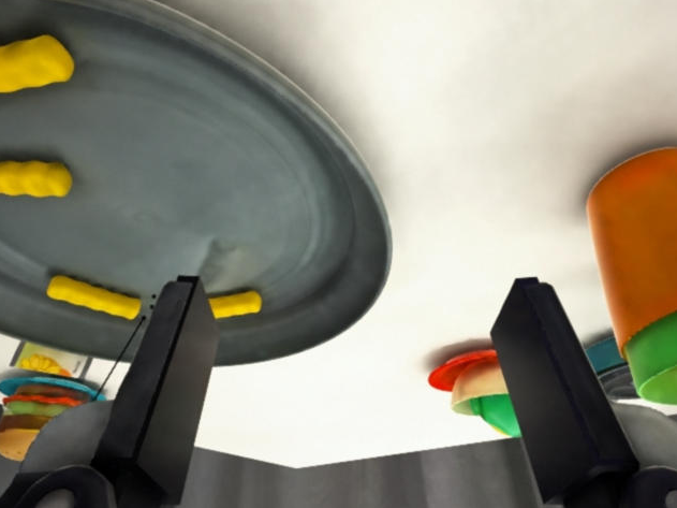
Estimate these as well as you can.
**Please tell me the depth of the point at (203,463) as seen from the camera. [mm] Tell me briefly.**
The z-distance from the camera to the point at (203,463) is 1514 mm.

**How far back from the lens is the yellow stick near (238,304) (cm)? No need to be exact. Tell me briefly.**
The yellow stick near (238,304) has a depth from the camera of 26 cm.

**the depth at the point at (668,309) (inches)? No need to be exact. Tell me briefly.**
The camera is separated from the point at (668,309) by 6 in.

